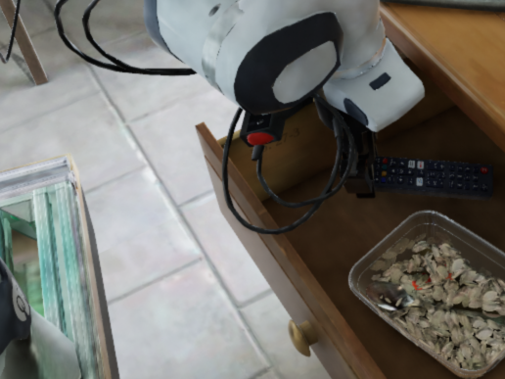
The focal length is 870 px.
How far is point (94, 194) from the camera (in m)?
1.954
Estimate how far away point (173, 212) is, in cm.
190.3
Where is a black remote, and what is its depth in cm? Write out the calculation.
Pixel: (474, 177)
Endpoints: (431, 195), (434, 160)
Size in pixels = sqrt((434 - 431)^2 + (195 - 160)^2) = 35 px
Real size ≈ 4.3 cm
Distance from the camera = focal length * real size / size in pixels = 870 * 4.3 / 35 = 106.9 cm
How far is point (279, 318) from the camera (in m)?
1.709
